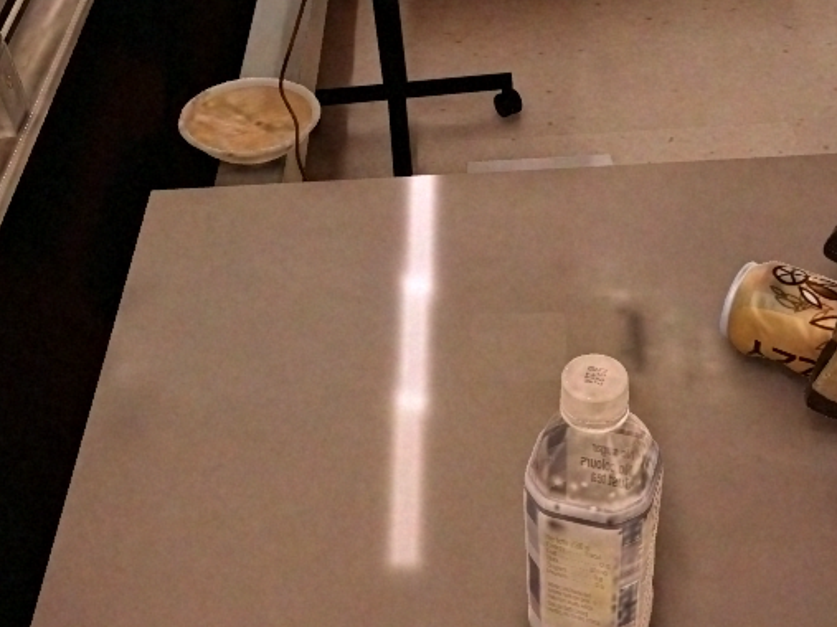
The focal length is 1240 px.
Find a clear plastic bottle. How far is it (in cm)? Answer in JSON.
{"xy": [588, 474], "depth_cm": 56.1}
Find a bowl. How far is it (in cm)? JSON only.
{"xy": [213, 121], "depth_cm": 184.9}
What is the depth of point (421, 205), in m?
0.963
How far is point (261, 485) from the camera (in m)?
0.773
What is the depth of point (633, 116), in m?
2.512
